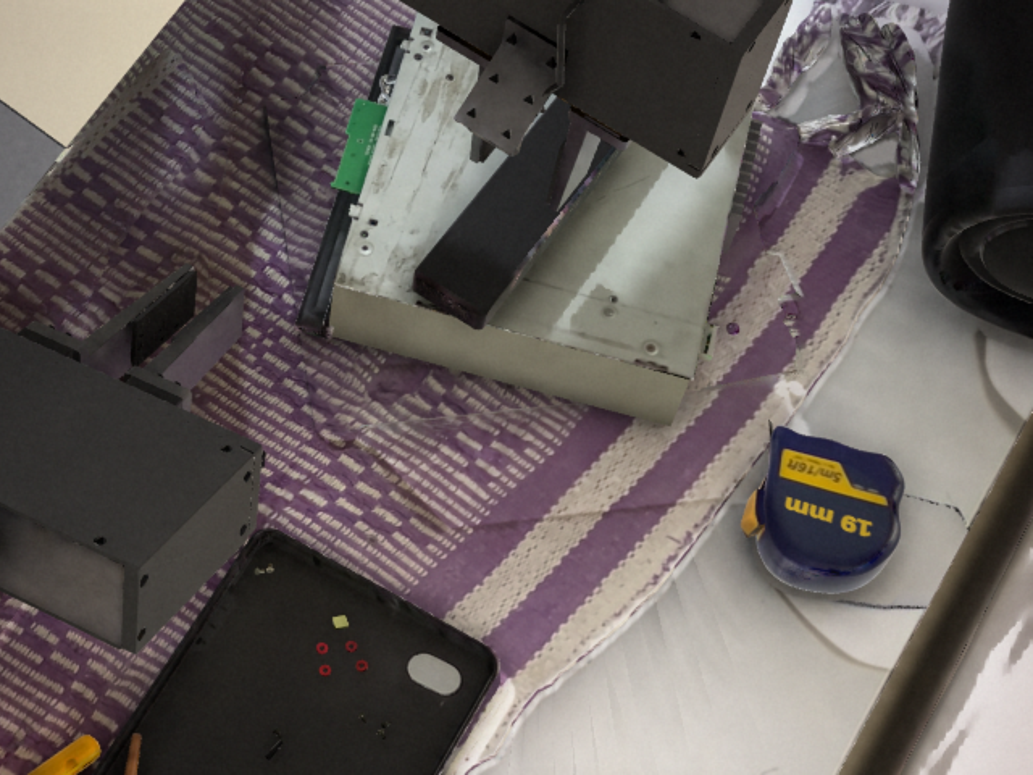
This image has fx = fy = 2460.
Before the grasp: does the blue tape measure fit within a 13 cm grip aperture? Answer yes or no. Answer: yes
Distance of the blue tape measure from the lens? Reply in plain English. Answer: The depth of the blue tape measure is 106.0 cm.
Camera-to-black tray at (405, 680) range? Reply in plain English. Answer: Seen from the camera, the black tray at (405, 680) lies at a depth of 103.7 cm.
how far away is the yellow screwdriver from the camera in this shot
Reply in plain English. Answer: From the look of it, the yellow screwdriver is 100.2 cm from the camera.
